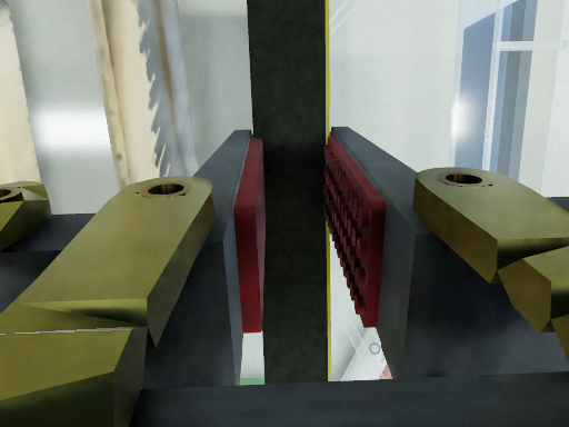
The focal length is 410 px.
**Question:** Given the point at (211, 201) and the point at (108, 13), return the one closer to the camera.
**Answer:** point at (211, 201)

**Question:** Given the point at (112, 112) and the point at (176, 215), return the one closer to the camera.
**Answer:** point at (176, 215)

**Question:** Which is nearer to us in this shot, the point at (311, 171) or the point at (106, 71)?
**Answer:** point at (106, 71)

**Question:** Estimate the distance from the camera to the point at (278, 156). (in inches)
**Answer:** 4.0

